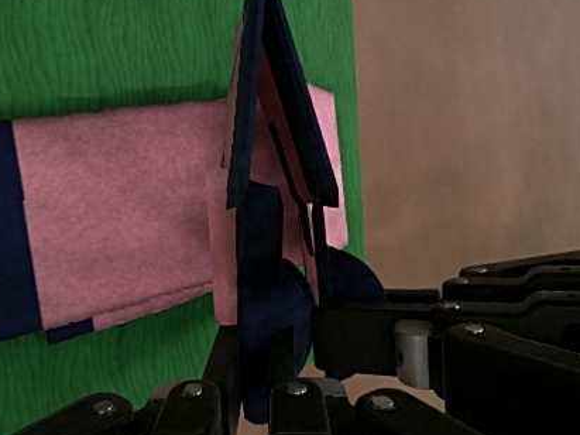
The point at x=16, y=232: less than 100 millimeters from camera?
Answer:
no
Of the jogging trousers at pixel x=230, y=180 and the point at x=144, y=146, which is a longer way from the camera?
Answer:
The more distant is the point at x=144, y=146.
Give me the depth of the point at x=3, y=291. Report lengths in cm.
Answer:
25.2 centimeters or so.
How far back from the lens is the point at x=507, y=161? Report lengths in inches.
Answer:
31.0 inches from the camera.
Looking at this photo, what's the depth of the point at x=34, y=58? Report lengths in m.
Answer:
That's 0.266 meters.
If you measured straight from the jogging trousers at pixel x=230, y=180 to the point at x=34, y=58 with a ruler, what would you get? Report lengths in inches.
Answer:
approx 6.3 inches
